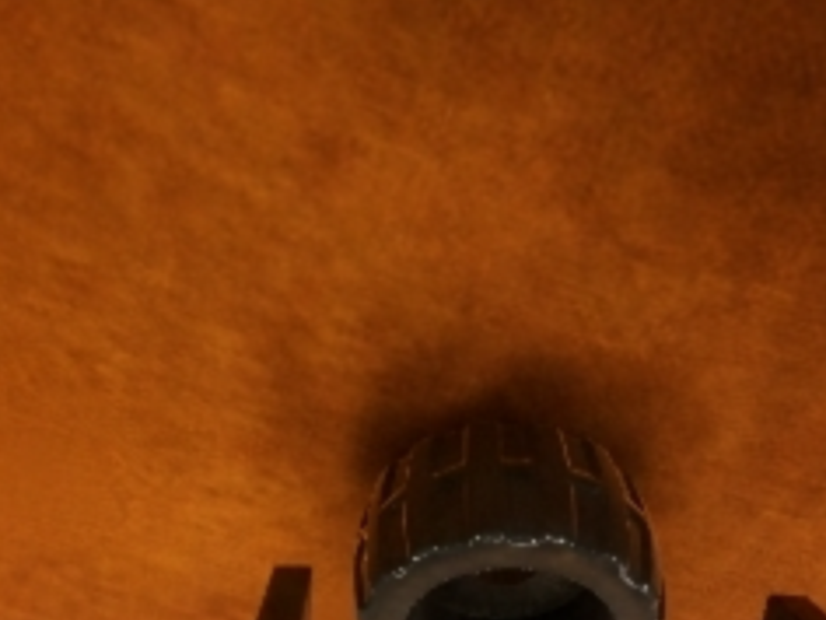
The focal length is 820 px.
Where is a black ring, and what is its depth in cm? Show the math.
Pixel: (523, 513)
Endpoints: (354, 567), (661, 567)
Apparent span = 661 − 354 = 307 px
True span ≈ 5.6 cm
Depth = focal length × true span ÷ apparent span = 820 × 5.6 ÷ 307 = 15.0 cm
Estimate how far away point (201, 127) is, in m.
0.127
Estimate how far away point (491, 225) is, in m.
0.135
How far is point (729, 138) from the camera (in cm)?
12.3
